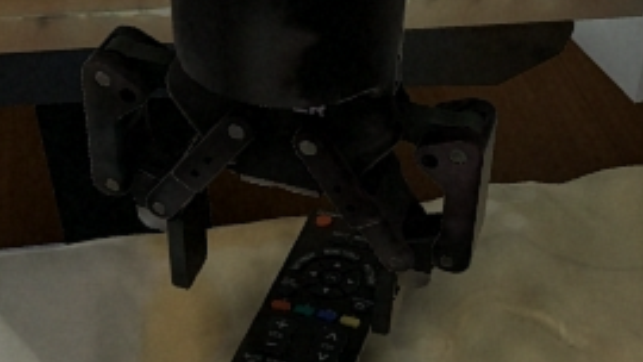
Between the point at x=75, y=141 and the black remote seen at x=322, y=284, the object deeper in the scene is the point at x=75, y=141.
In this image, the point at x=560, y=120 is behind the point at x=136, y=165 by roughly 54.3 inches.
The point at x=5, y=5 appears at a camera distance of 26.8 inches.
